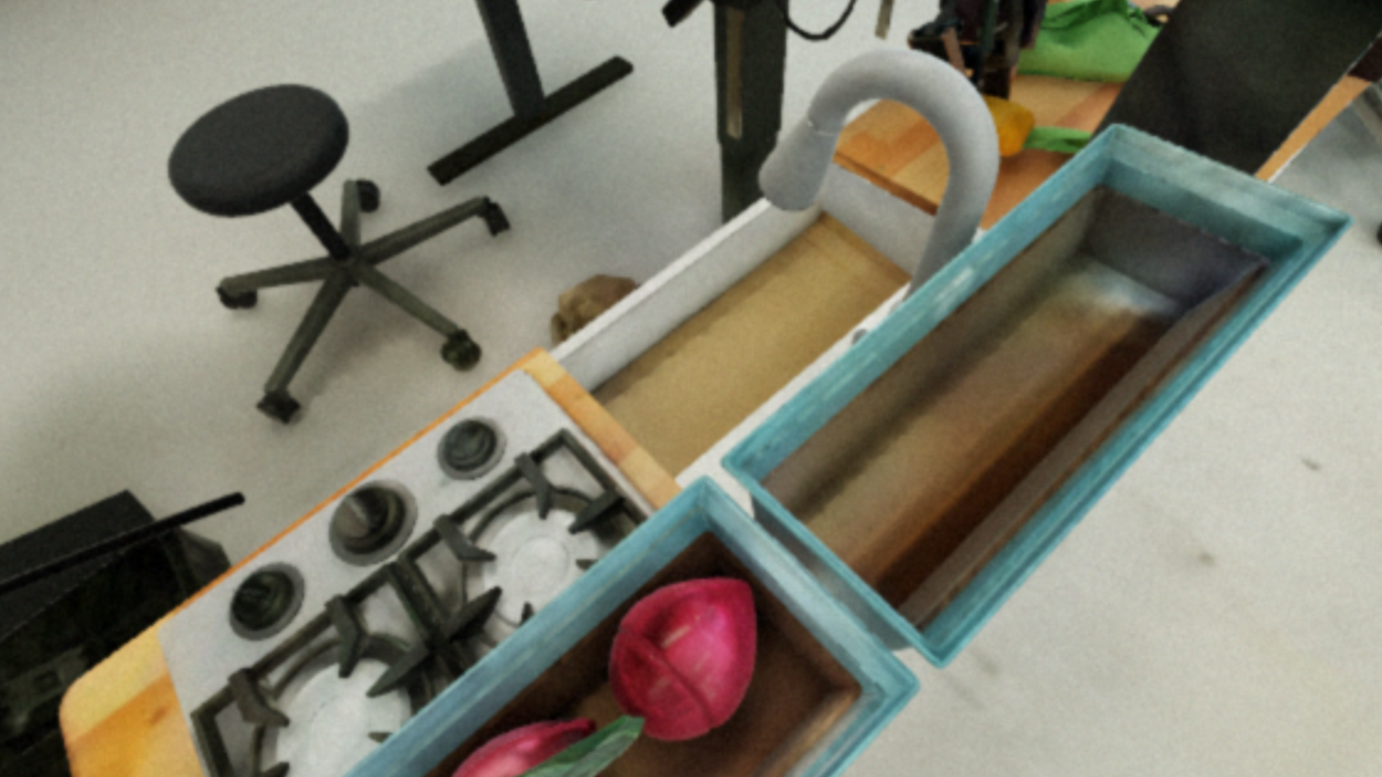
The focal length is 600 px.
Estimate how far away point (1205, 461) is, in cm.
93.0
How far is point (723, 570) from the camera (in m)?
0.258
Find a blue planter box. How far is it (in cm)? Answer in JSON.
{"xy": [1158, 273], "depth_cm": 30.5}
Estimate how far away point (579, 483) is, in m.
0.402
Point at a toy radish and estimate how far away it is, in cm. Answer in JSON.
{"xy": [708, 624], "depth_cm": 20.3}
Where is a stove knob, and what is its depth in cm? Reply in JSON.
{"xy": [374, 530], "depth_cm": 38.8}
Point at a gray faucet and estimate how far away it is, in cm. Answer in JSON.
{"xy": [809, 139], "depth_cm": 31.0}
